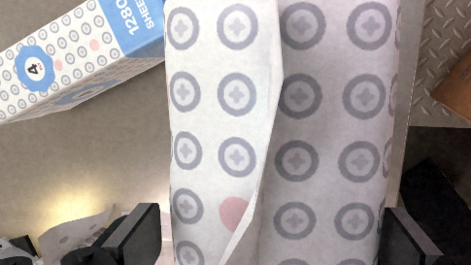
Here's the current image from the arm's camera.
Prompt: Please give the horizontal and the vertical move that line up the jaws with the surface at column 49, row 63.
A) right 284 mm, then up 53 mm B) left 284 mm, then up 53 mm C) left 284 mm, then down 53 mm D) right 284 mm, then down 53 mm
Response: B

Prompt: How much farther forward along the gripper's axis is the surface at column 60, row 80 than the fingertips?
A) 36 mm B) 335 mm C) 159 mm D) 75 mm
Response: B

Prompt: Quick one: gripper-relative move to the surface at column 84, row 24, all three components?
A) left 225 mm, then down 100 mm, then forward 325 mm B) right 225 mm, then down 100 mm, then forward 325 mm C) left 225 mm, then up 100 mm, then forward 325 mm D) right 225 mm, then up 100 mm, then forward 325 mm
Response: C

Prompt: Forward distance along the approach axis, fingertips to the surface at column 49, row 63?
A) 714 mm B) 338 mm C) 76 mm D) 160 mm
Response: B

